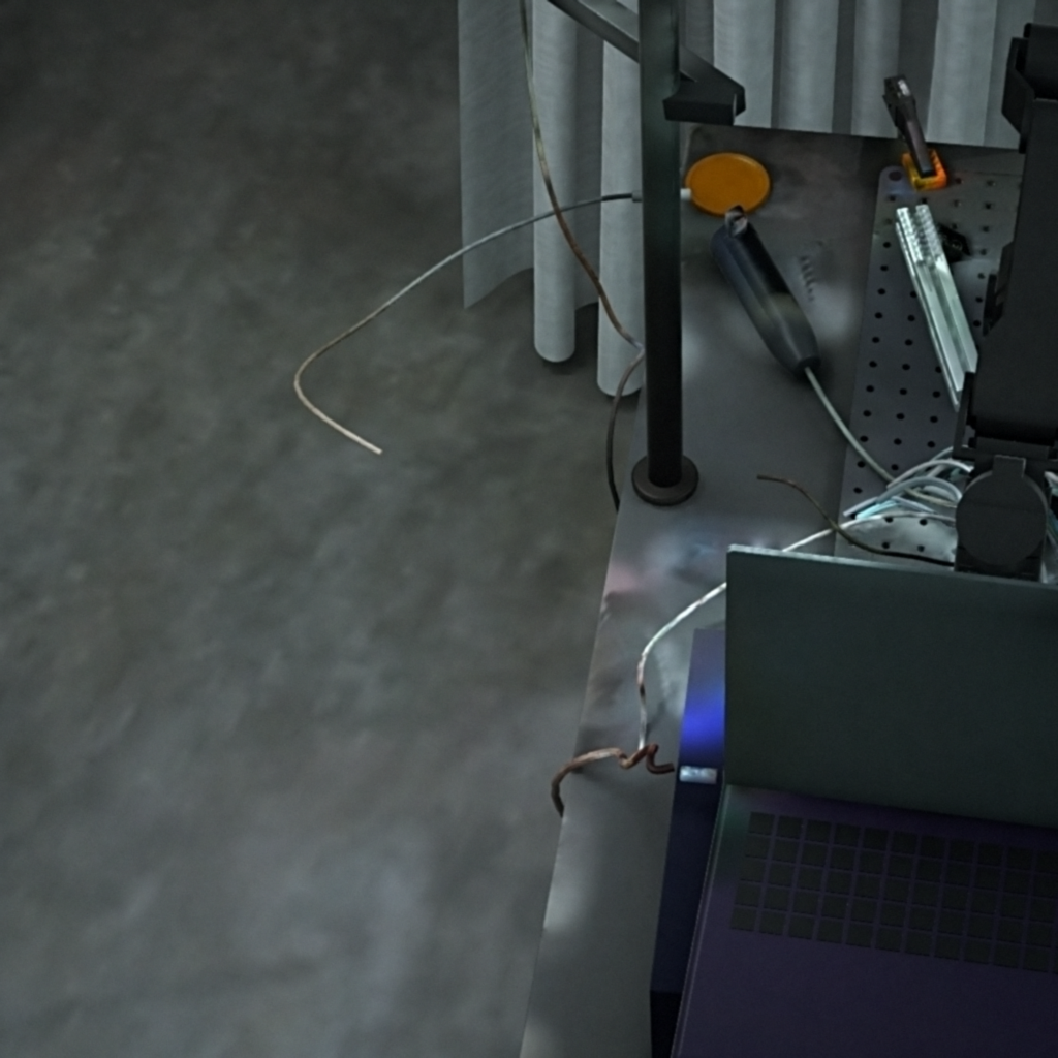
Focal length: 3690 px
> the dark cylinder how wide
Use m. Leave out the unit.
0.04
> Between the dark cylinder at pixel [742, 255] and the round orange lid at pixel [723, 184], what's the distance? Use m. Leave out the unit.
0.12
